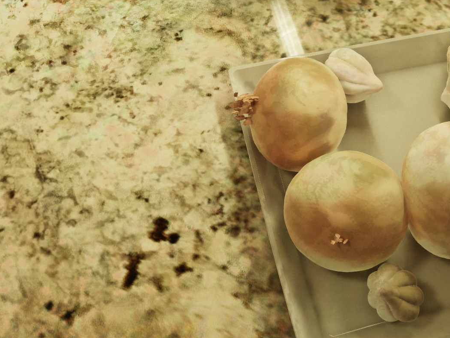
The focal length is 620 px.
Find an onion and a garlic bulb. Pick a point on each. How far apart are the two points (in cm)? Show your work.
Onion: at (367, 205), depth ≈ 44.1 cm
Garlic bulb: at (401, 299), depth ≈ 44.1 cm
Difference in the image plane ≈ 7.1 cm
Depth difference = 44.1 - 44.1 = 0.0 cm
Total distance = √(difference in the image plane² + depth difference²) = √(7.1² + 0.0²) = 7.1 cm
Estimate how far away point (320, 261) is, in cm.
46.6
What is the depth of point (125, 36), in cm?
64.4
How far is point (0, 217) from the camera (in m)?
0.536
